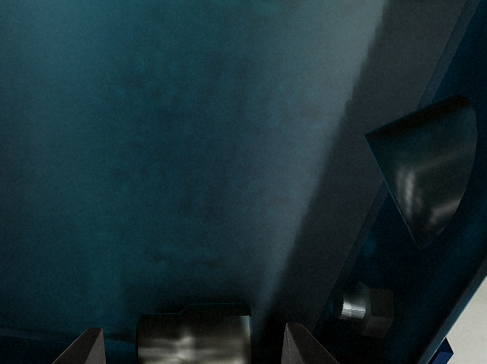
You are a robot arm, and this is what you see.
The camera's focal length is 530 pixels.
Is the spot at 366,173 higher or lower than the gripper's aim point in the wrist camera, and by what distance, in millimetres?
Up 36 mm

The gripper tips — how far from the spot at 187,171, in millimetres?
About 38 mm

what's the forward distance to the spot at 49,14 from the fingertips along the gripper's pointing direction
Answer in millimetres.
About 7 mm

